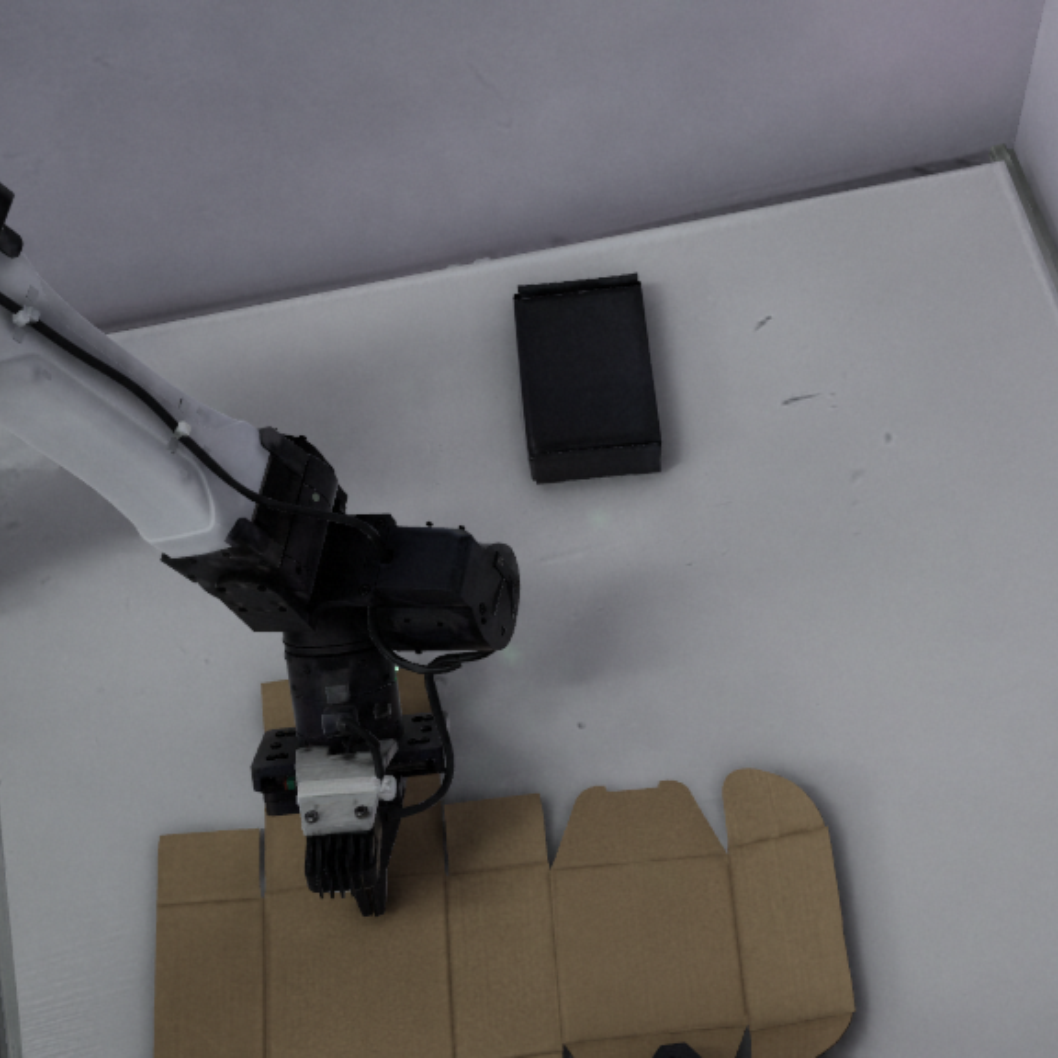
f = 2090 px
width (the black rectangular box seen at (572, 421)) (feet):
0.3
